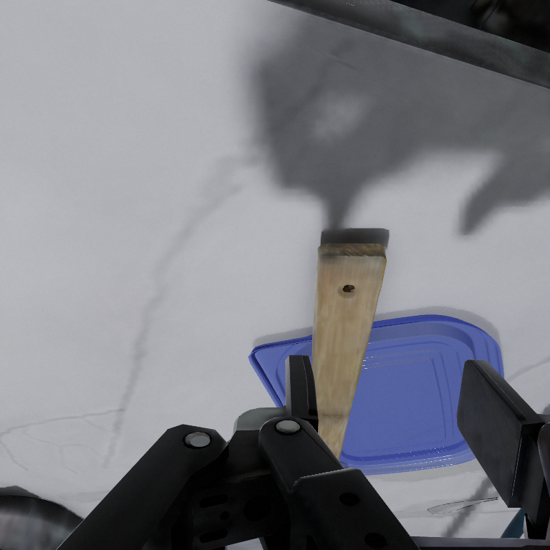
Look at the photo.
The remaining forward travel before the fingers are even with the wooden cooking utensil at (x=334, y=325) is 8.0 centimetres.
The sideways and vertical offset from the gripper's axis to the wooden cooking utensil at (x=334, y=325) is 0.5 centimetres to the left and 1.2 centimetres down.
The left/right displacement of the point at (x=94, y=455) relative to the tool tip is 15.4 centimetres to the left.
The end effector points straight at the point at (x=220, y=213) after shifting 5.3 centimetres to the left and 3.9 centimetres up.
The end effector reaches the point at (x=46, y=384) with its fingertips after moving 16.0 centimetres to the left, 6.9 centimetres down and 13.6 centimetres forward.
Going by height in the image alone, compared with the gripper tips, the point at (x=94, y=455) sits lower.
